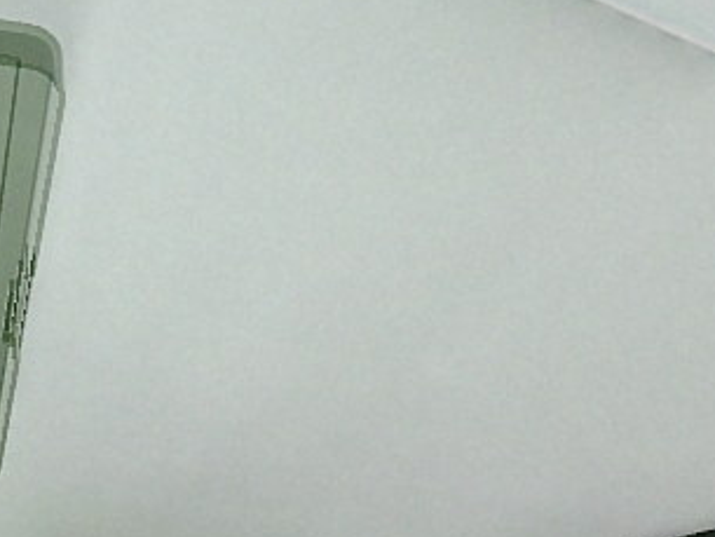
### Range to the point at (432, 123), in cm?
27 cm

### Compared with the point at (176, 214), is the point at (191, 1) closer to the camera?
yes

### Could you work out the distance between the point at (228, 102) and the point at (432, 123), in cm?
5 cm

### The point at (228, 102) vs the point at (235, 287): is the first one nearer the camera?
yes

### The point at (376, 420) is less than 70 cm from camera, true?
yes

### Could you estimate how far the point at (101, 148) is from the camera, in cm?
27 cm

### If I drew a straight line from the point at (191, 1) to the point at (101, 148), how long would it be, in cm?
5 cm

